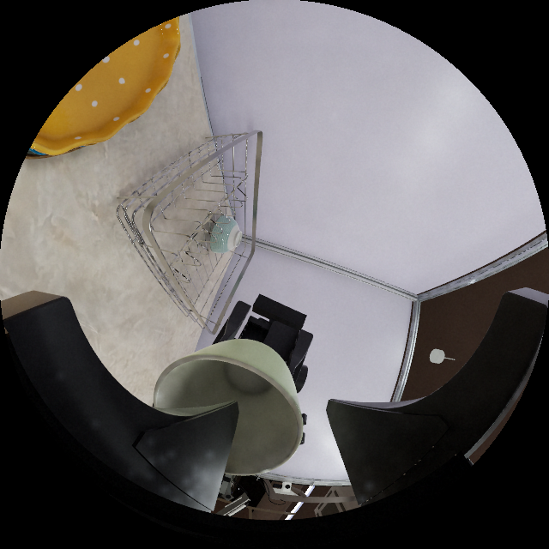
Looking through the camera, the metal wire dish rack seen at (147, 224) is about 143 mm away.
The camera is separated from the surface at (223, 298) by 811 mm.
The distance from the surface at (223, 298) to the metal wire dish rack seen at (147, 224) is 694 mm.
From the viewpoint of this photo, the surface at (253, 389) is 161 mm away.
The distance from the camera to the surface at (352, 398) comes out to 680 mm.
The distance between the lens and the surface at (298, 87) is 227 mm.
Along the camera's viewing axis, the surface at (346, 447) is 60 mm out.
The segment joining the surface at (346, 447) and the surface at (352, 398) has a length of 842 mm.
